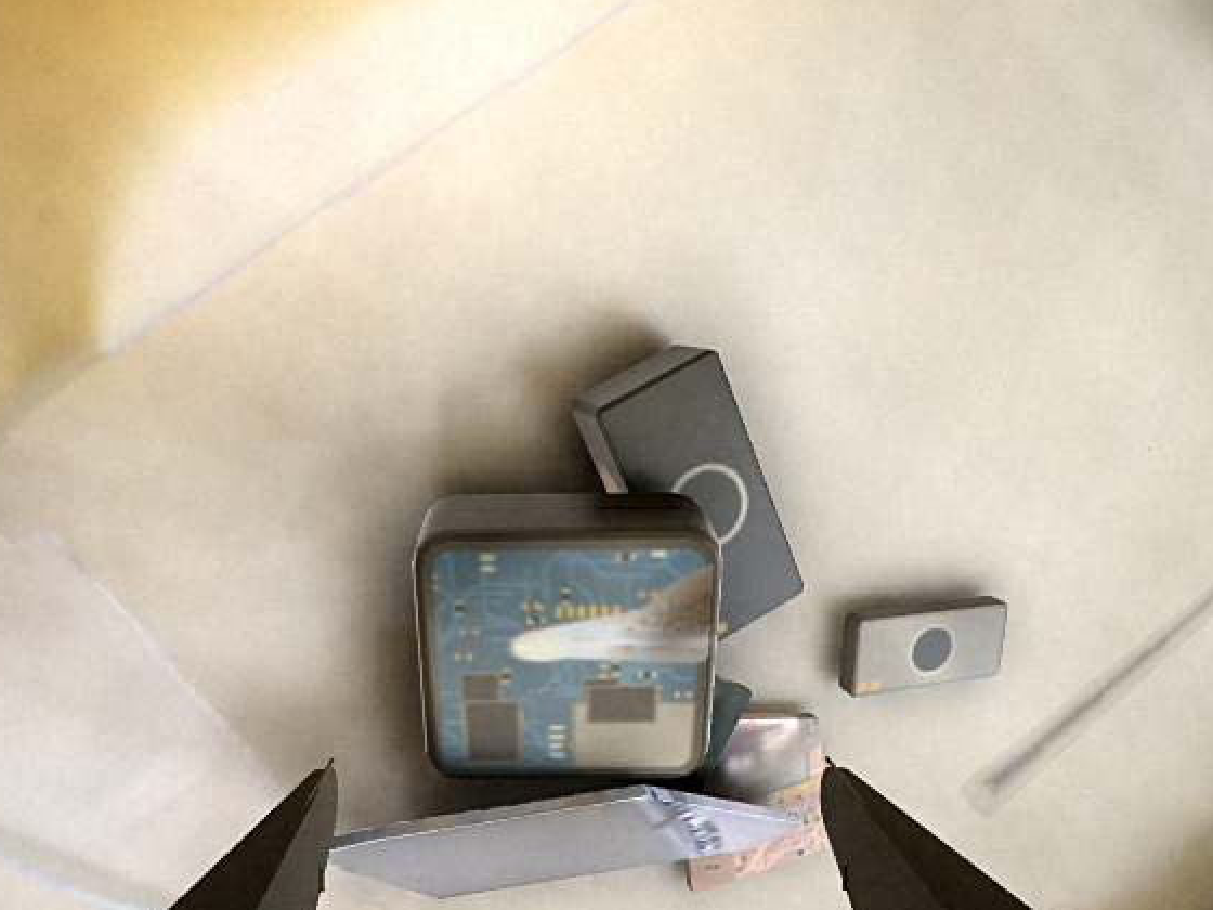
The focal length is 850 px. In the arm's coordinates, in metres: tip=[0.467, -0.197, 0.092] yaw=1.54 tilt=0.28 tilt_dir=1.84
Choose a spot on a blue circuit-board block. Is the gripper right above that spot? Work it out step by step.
Blue circuit-board block: pixel (510, 618)
Spot straight below the gripper: (527, 691)
Offset right in the picture ≈ -0.002 m
Offset up in the picture ≈ 0.011 m
Picture right, in the arm's axes = (cos(yaw), sin(yaw)) = (cos(1.54), sin(1.54)) = (0.031, 1.000)
Picture up, in the arm's axes = (-sin(yaw), cos(yaw)) = (-1.000, 0.031)
Move = offset right * picture right + offset up * picture up = -0.002 * (0.031, 1.000) + 0.011 * (-1.000, 0.031) = (-0.011, -0.002) m
Goal = tip + move = (0.467, -0.197) + (-0.011, -0.002) = (0.456, -0.199) m
Distance to move = sqrt((-0.011)^2 + (-0.002)^2) = 0.011 m
Lined up (within 0.02 m)? 0.011 < 0.02, so yes
